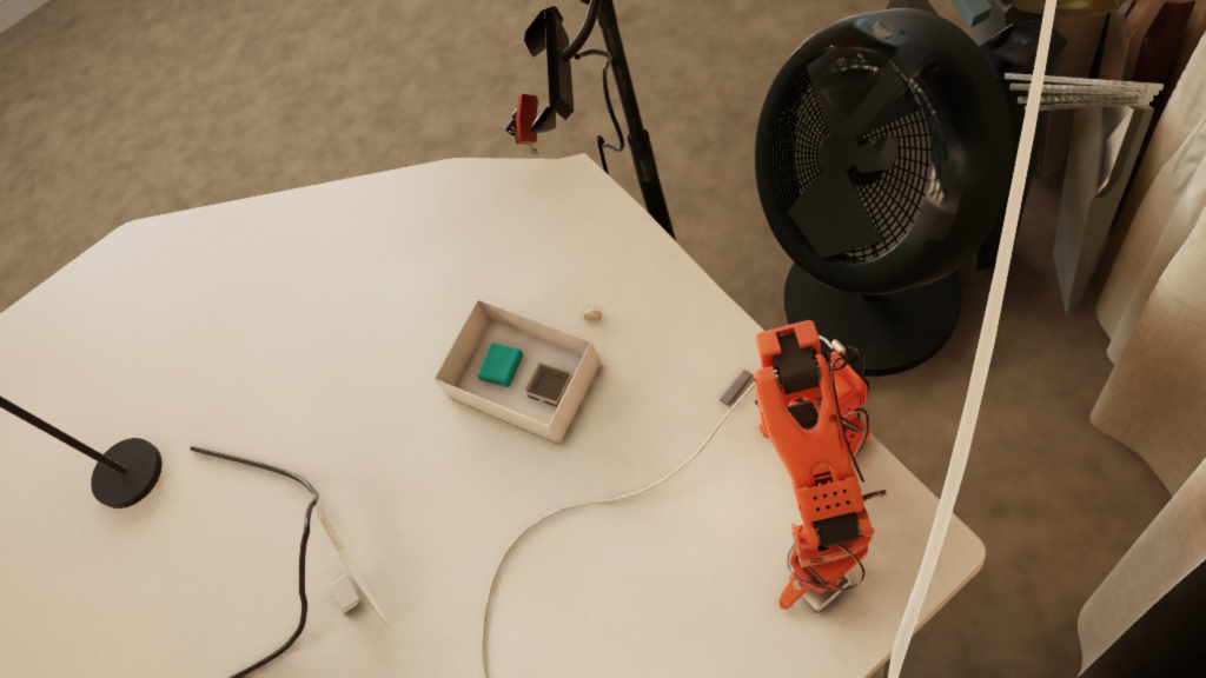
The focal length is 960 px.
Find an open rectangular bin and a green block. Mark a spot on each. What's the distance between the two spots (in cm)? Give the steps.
Open rectangular bin: pixel (477, 344), depth ≈ 117.8 cm
Green block: pixel (504, 364), depth ≈ 113.9 cm
Gap in the image plane ≈ 4.4 cm
Depth gap = 117.8 - 113.9 = 3.9 cm
Distance = √(gap in the image plane² + depth gap²) = √(4.4² + 3.9²) = 5.9 cm
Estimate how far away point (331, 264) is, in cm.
129.8
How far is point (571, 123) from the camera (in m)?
2.338
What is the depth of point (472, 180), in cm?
131.5
